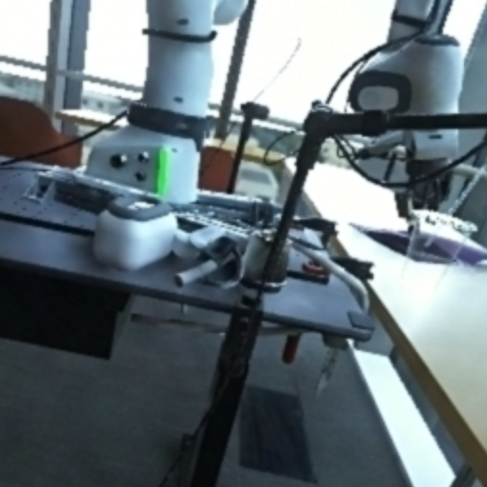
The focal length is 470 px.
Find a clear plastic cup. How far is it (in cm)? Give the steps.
Pixel: (426, 255)
Opposite edges: (423, 292), (443, 225)
Size in the image = √((443 - 423)² + (292 - 225)²) = 70 px
Real size ≈ 11.7 cm
Depth = focal length × real size / size in the image = 470 × 11.7 / 70 = 78.6 cm
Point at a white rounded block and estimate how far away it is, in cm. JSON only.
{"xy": [128, 231], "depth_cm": 58.3}
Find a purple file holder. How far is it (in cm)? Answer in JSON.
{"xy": [397, 243], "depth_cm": 109.7}
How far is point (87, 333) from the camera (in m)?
0.692
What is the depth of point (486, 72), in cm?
171.1
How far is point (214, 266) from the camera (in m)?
0.643
